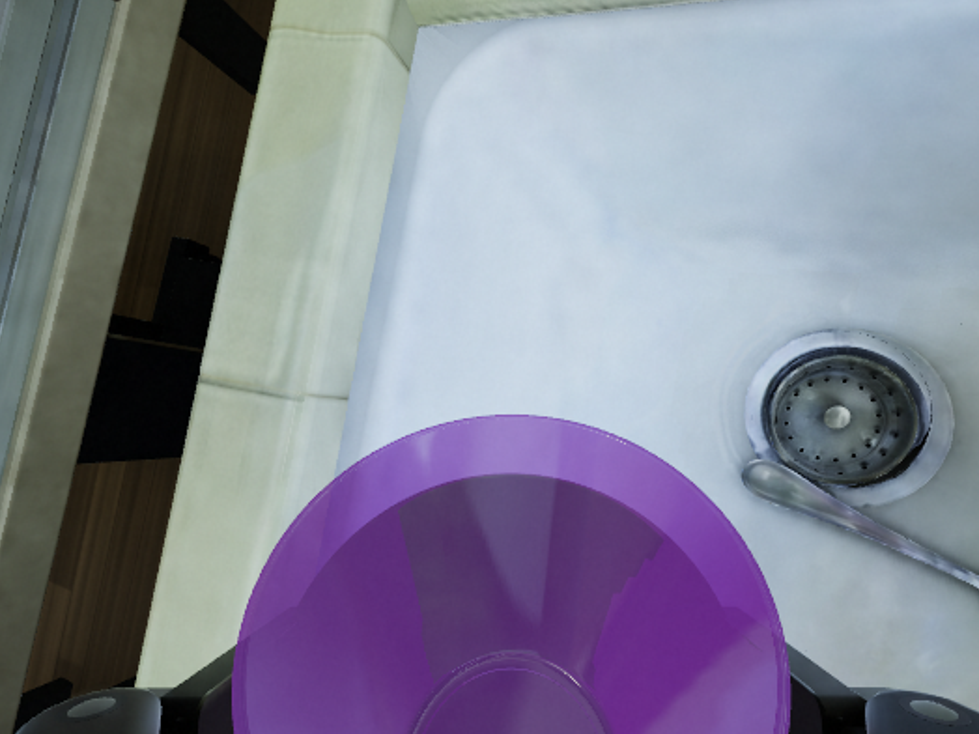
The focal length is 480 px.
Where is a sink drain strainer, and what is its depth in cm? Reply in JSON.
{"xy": [847, 413], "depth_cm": 30.8}
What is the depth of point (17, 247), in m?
0.23
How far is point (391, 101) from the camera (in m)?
0.22
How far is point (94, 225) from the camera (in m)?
0.25
